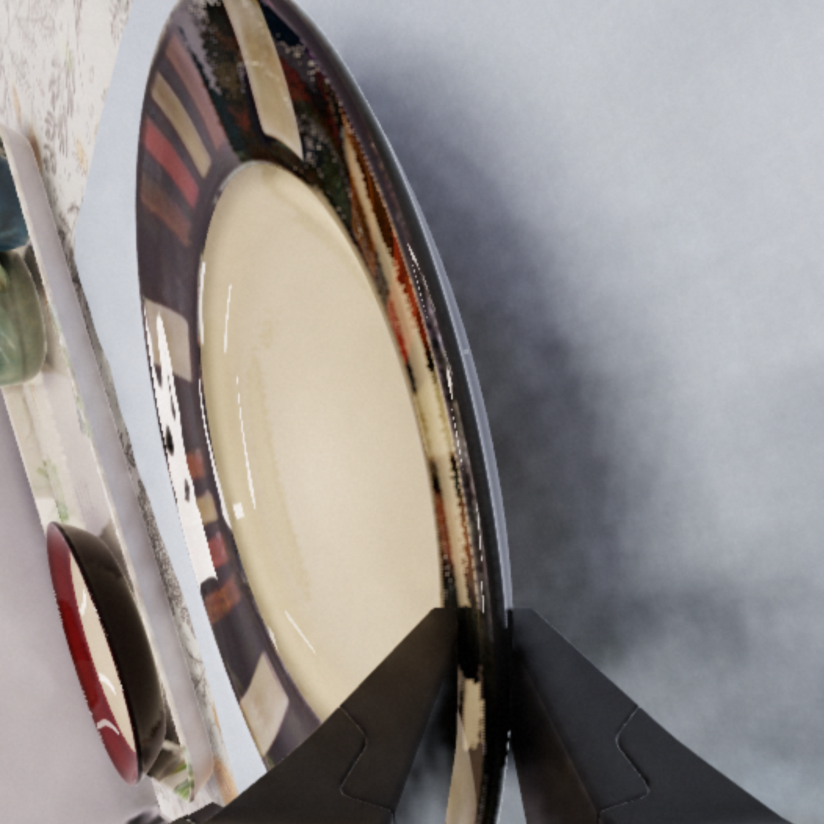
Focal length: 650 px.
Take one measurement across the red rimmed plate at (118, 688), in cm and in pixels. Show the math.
True size ≈ 17.7 cm
Edge pixels: (72, 526), (148, 771)
Apparent size = sqrt((148 - 72)^2 + (771 - 526)^2) = 257 px
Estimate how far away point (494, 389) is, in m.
0.144
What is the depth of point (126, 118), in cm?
26.9
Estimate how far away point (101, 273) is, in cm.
35.1
